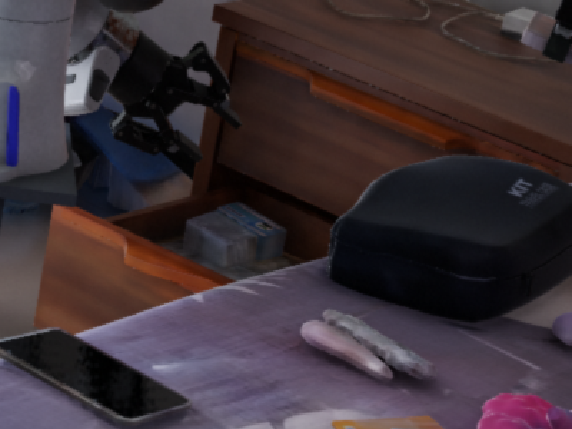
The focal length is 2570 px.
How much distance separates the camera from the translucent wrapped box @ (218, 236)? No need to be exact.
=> 3.0 metres
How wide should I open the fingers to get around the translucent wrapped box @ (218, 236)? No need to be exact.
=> 0.1 metres
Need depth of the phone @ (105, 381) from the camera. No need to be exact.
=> 2.0 metres
